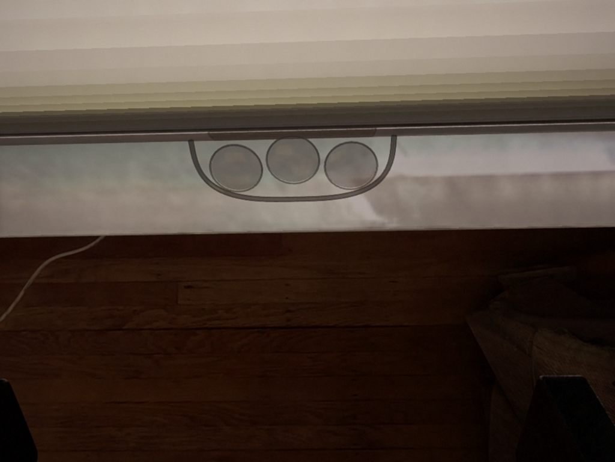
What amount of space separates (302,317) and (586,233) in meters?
0.632

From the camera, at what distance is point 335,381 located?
114.2cm

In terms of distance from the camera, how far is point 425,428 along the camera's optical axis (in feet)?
3.731

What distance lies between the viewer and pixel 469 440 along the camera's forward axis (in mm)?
1135

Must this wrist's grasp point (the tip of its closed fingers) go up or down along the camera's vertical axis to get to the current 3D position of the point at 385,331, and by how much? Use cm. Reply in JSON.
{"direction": "down", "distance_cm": 19.2}

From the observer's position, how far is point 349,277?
44.99 inches

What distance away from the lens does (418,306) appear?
113.9 cm

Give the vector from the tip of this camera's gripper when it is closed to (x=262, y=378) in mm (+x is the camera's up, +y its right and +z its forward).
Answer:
(-294, -92, 1044)

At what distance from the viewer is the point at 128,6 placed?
0.058 metres

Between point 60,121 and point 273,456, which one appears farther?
point 273,456

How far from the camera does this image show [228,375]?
1.148m

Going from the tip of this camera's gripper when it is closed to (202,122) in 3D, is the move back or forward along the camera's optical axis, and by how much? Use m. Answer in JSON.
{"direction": "forward", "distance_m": 0.030}

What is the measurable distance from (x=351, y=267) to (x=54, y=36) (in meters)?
1.086

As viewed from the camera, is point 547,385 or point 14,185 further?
point 14,185

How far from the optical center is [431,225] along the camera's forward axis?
0.362 m

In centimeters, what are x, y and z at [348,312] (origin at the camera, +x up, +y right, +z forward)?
(-17.6, 8.9, 114.2)

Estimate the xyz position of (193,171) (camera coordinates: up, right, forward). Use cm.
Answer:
(4.1, -7.9, 36.5)

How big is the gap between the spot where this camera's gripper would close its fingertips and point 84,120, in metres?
0.075

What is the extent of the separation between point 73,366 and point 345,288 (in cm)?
61.7

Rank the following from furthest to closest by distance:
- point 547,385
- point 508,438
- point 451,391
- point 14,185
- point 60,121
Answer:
point 451,391 > point 508,438 > point 14,185 > point 60,121 > point 547,385

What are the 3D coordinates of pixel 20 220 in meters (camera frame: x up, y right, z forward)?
(0.007, -0.200, 0.370)

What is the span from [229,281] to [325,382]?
0.987ft

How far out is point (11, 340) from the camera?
1160 millimetres

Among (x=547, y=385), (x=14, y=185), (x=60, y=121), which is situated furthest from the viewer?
(x=14, y=185)

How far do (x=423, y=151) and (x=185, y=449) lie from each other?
1.009 metres

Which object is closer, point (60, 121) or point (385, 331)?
point (60, 121)
